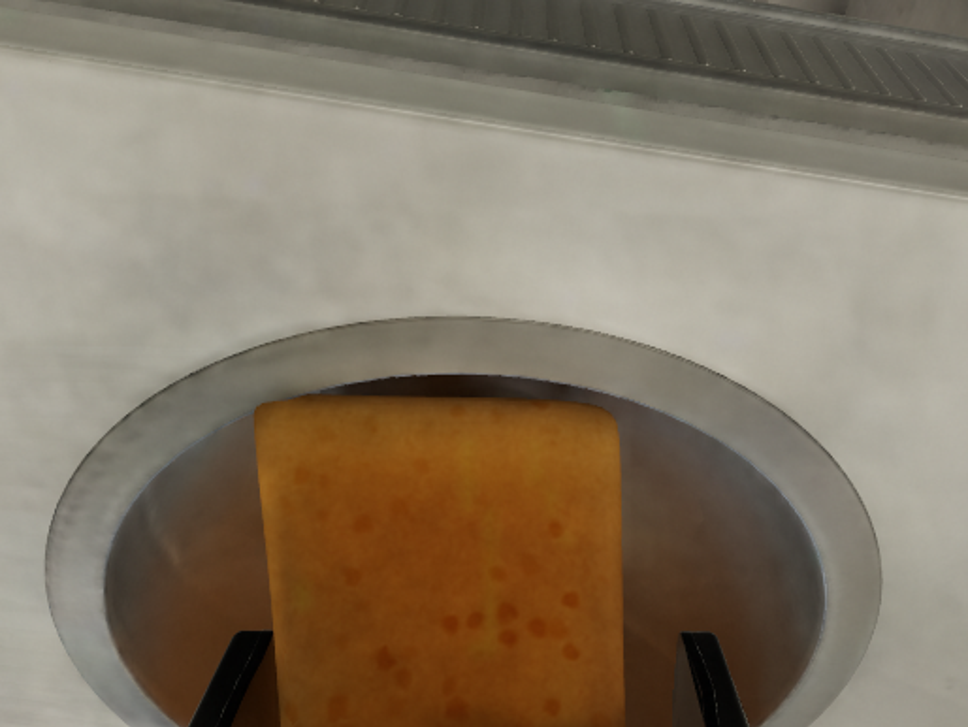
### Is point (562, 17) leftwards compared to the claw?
no

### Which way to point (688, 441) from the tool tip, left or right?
From what I can see, right.

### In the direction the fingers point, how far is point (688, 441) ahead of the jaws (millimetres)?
Still 48 millimetres.

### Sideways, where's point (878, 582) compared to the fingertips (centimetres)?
It's 7.7 centimetres right.

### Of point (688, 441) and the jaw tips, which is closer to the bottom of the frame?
The jaw tips are nearer the bottom of the frame than point (688, 441).

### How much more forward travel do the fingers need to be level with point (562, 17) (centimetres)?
Around 2.8 centimetres to go.

